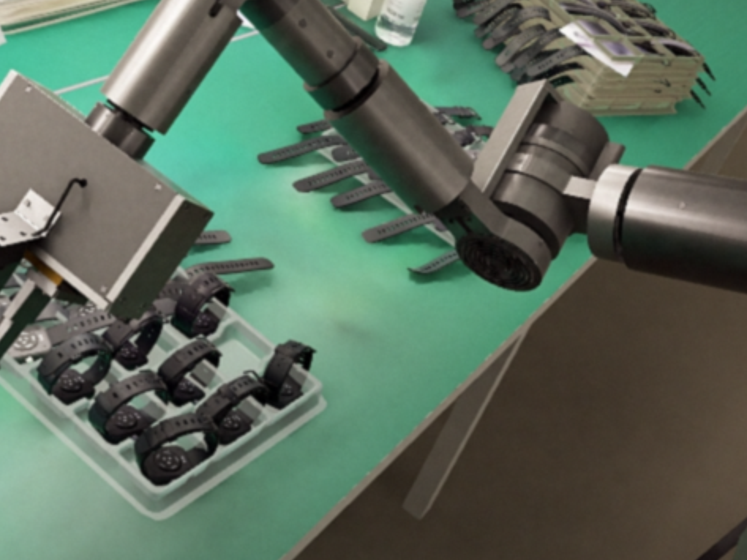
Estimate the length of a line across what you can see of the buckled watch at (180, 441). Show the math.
Actual span: about 7.2 cm
Edges: (139, 468), (213, 420)
Span in pixels = sqrt((213 - 139)^2 + (468 - 420)^2) = 88 px
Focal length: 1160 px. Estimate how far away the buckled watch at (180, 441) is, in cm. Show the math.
Depth = focal length * actual span / span in pixels = 1160 * 7.2 / 88 = 94.9 cm
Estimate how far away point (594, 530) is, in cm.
221.0
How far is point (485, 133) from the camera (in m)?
1.61
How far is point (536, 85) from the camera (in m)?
0.93
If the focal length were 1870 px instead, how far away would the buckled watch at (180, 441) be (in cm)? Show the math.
Depth = focal length * actual span / span in pixels = 1870 * 7.2 / 88 = 153.0 cm
